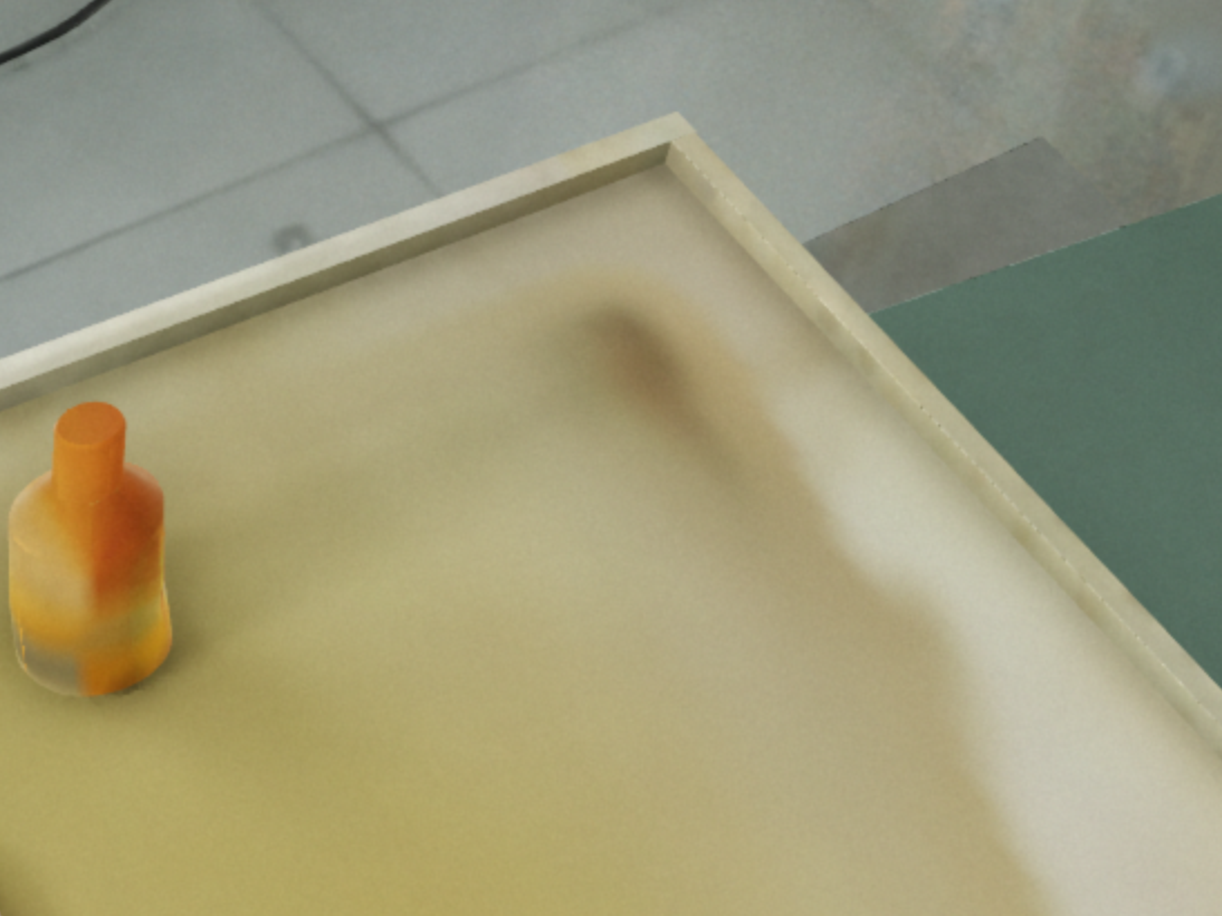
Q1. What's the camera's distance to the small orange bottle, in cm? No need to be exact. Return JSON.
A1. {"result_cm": 61}

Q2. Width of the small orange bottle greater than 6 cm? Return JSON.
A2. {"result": false}

